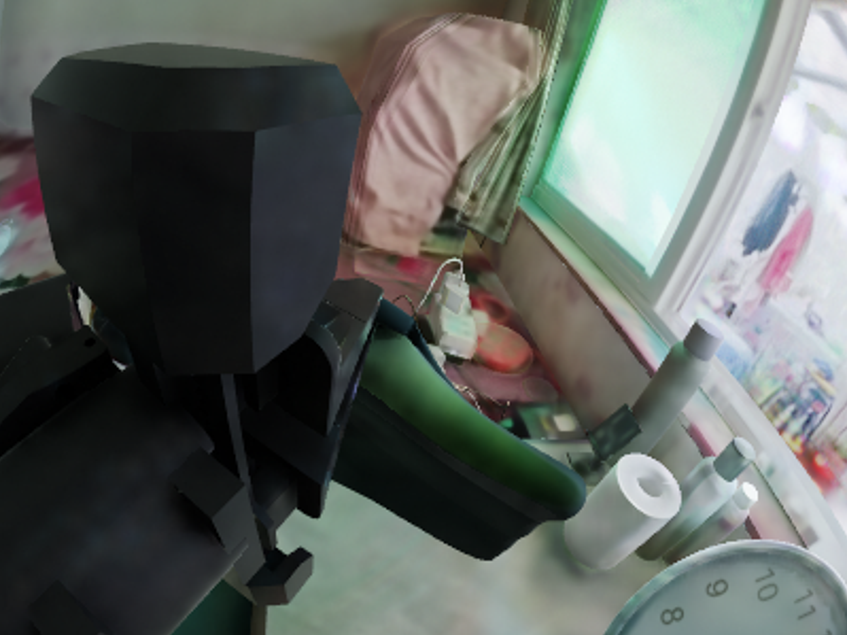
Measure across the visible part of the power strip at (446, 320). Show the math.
Real size ≈ 9.8 cm
Edge pixels: (431, 323), (473, 315)
Size in the image = sqrt((473 - 431)^2 + (323 - 315)^2) = 43 px
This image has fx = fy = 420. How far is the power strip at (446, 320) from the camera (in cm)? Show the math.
Depth = focal length * real size / size in the image = 420 * 9.8 / 43 = 95.7 cm
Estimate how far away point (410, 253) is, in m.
1.33
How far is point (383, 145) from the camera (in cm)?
121.0
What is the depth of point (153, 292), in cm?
4.2
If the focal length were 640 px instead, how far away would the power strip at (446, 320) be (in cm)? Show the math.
Depth = focal length * real size / size in the image = 640 * 9.8 / 43 = 145.9 cm
